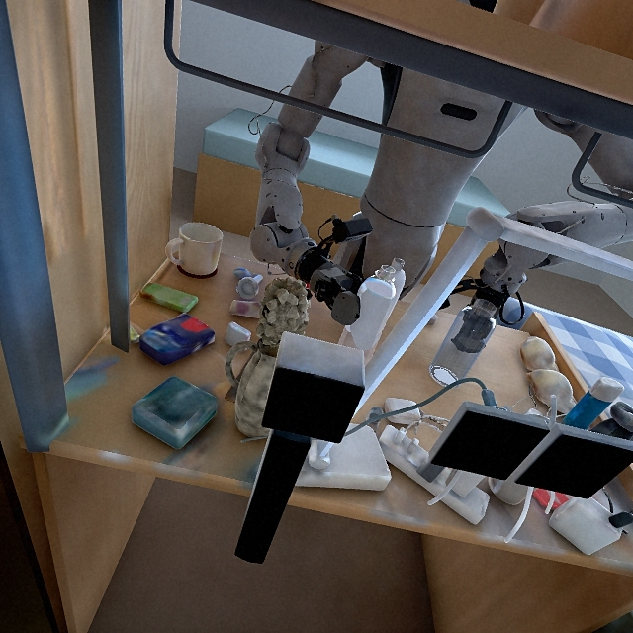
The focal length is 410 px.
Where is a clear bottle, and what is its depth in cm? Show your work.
Position in the image: (467, 326)
Opposite edges: (442, 384), (487, 300)
Apparent size = √((487 - 442)² + (384 - 300)²) = 95 px
Actual size ≈ 17.5 cm
Distance = focal length × actual size / apparent size = 410 × 17.5 / 95 = 75.5 cm
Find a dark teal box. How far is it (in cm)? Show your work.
Position in the image: (188, 410)
Opposite edges: (147, 394), (202, 427)
Apparent size = √((202 - 147)² + (427 - 394)²) = 64 px
Actual size ≈ 8.5 cm
Distance = focal length × actual size / apparent size = 410 × 8.5 / 64 = 54.5 cm
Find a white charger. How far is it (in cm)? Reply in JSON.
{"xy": [587, 518], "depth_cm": 54.6}
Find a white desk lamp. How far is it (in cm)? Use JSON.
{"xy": [405, 331], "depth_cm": 41.0}
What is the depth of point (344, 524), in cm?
131.1
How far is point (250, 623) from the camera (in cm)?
103.7
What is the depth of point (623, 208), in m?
0.770
